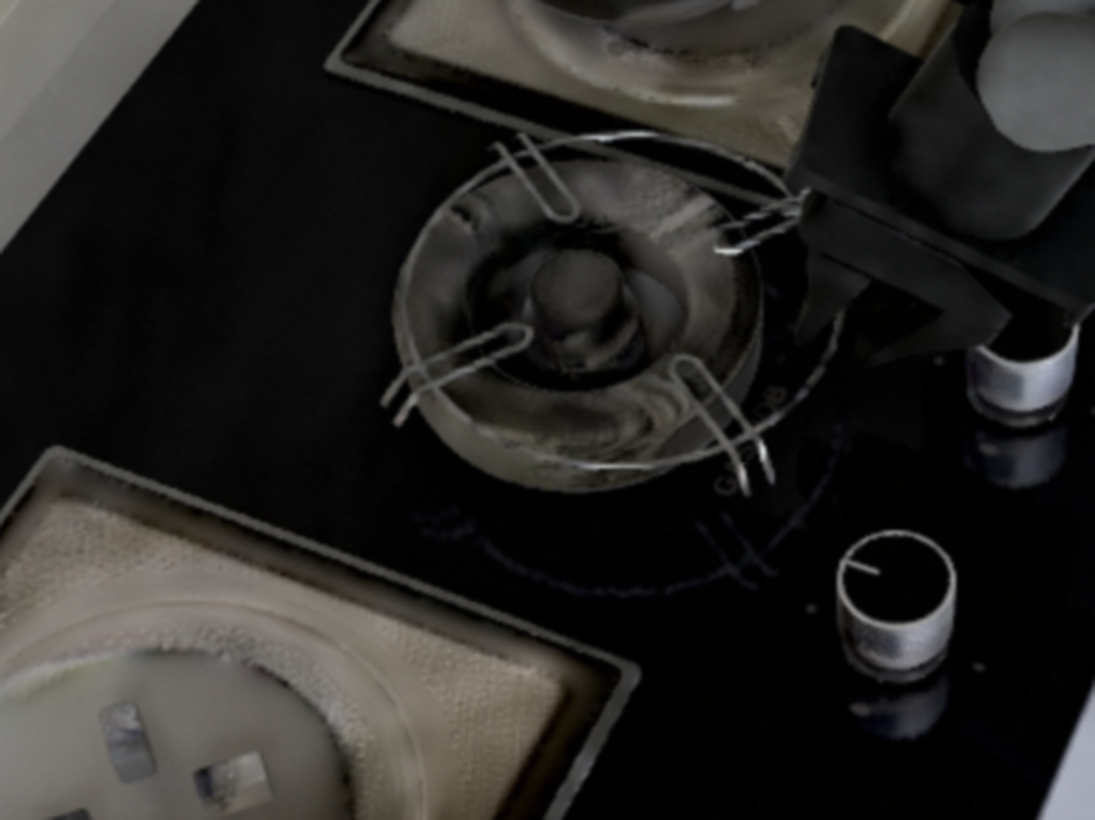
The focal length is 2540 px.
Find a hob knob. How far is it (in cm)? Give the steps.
Position in the image: (906, 617)
Endpoints: (896, 531), (896, 674)
Size in the image = 674 - 531 = 143 px
Real size ≈ 4.5 cm
Depth = focal length * real size / size in the image = 2540 * 4.5 / 143 = 79.9 cm
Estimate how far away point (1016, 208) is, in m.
0.75
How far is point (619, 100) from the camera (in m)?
0.96
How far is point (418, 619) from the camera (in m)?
0.82
